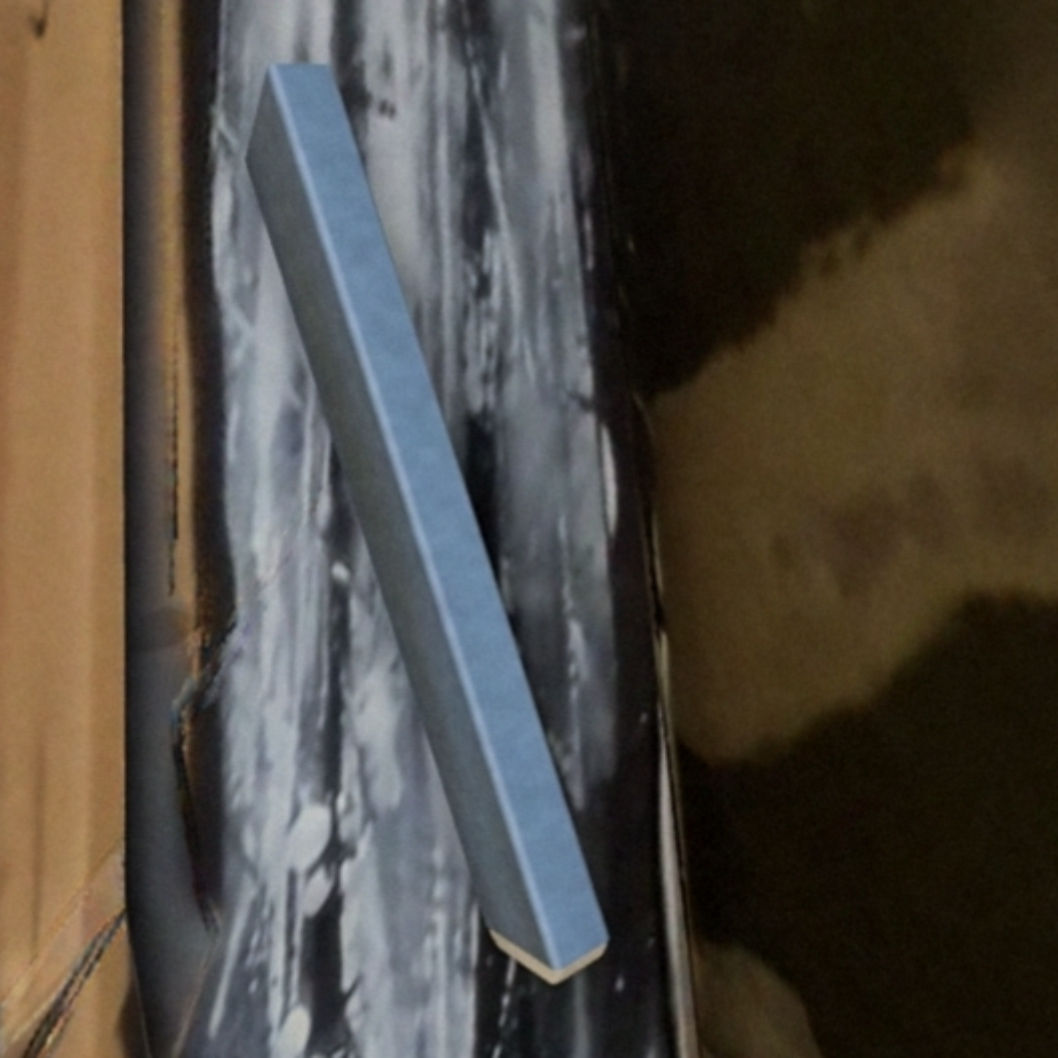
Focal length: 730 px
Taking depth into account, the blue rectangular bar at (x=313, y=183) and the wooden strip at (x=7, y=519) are 10.1 cm apart.
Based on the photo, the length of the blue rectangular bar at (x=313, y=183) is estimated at 22.1 cm.
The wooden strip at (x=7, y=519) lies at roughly 14.8 cm from the camera.
